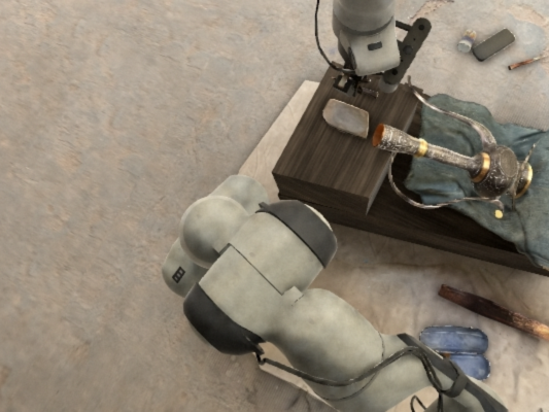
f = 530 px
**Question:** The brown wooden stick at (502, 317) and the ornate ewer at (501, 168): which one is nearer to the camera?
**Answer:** ornate ewer

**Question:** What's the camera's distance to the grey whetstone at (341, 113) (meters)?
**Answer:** 1.06

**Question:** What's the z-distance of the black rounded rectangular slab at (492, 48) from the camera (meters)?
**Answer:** 1.39

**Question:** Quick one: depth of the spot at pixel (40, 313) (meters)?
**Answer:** 1.38

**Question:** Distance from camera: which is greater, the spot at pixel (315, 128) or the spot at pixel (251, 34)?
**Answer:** spot at pixel (251, 34)

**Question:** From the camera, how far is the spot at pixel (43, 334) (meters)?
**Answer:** 1.37

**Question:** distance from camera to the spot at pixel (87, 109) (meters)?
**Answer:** 1.51

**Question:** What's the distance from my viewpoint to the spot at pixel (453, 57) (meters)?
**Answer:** 1.42

